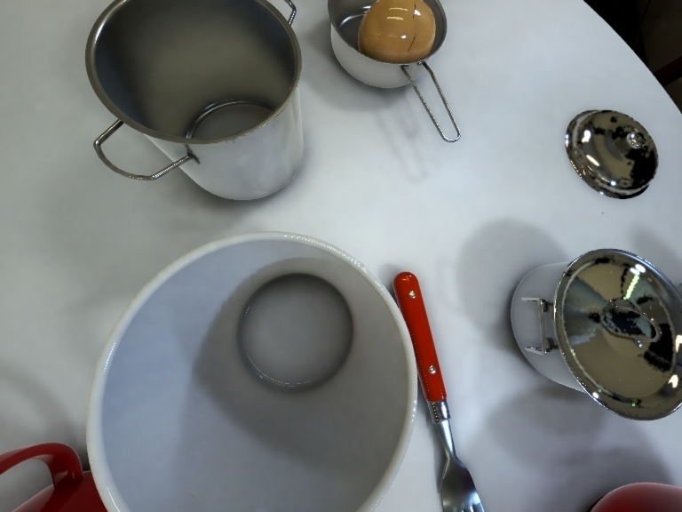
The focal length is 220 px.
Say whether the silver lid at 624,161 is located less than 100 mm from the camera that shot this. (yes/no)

No

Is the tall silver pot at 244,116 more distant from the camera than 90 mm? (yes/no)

Yes

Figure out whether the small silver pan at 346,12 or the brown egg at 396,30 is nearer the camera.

The brown egg

